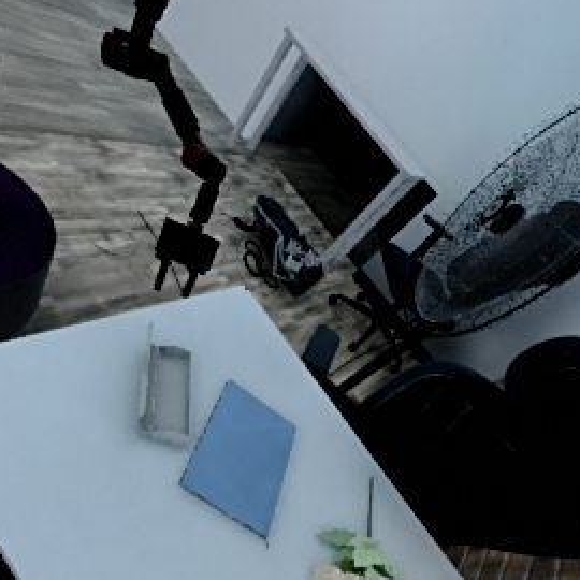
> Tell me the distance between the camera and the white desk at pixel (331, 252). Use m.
Around 2.91 m.
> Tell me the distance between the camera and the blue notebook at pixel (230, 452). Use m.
Around 0.55 m.
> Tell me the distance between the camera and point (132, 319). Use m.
Around 0.62 m.
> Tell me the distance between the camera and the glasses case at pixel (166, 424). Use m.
Around 0.53 m.
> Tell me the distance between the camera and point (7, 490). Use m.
Around 0.35 m.
